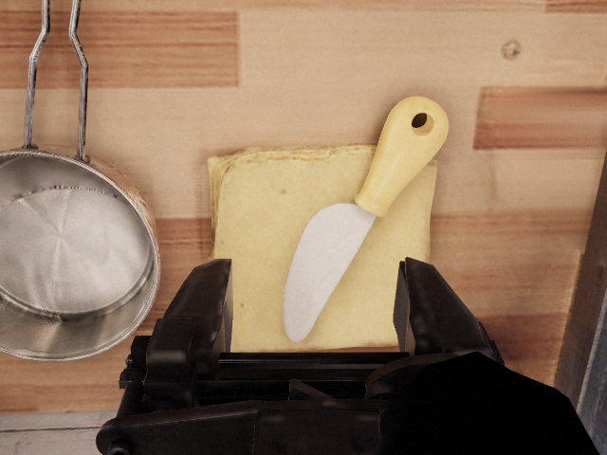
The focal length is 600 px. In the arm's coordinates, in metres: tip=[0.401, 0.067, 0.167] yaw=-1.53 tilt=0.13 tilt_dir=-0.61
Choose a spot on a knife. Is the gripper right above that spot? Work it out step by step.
Knife: at (321, 235)
Where the gripper would land: (296, 195)
Offset right in the picture ≈ 0.012 m
Offset up in the picture ≈ -0.020 m
Picture right, in the arm's axes = (cos(yaw), sin(yaw)) = (cos(-1.53), sin(-1.53)) = (0.041, -0.999)
Picture up, in the arm's axes = (-sin(yaw), cos(yaw)) = (0.999, 0.041)
Move = offset right × picture right + offset up × picture up = 0.012 × (0.041, -0.999) + (-0.020) × (0.999, 0.041) = (-0.019, -0.013) m
Goal = tip + move = (0.401, 0.067) + (-0.019, -0.013) = (0.382, 0.054) m
Distance to move = √((-0.019)² + (-0.013)²) = 0.023 m
Lined up (within 0.02 m)? 0.023 ≥ 0.02, so no
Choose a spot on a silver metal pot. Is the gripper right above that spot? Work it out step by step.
Silver metal pot: at (87, 241)
Where the gripper would land: (296, 195)
Offset right in the picture ≈ -0.099 m
Offset up in the picture ≈ -0.023 m
Picture right, in the arm's axes = (cos(yaw), sin(yaw)) = (cos(-1.53), sin(-1.53)) = (0.041, -0.999)
Picture up, in the arm's axes = (-sin(yaw), cos(yaw)) = (0.999, 0.041)
Move = offset right × picture right + offset up × picture up = -0.099 × (0.041, -0.999) + (-0.023) × (0.999, 0.041) = (-0.027, 0.098) m
Goal = tip + move = (0.401, 0.067) + (-0.027, 0.098) = (0.374, 0.165) m
Distance to move = √((-0.027)² + 0.098²) = 0.102 m
Lined up (within 0.02 m)? 0.102 ≥ 0.02, so no
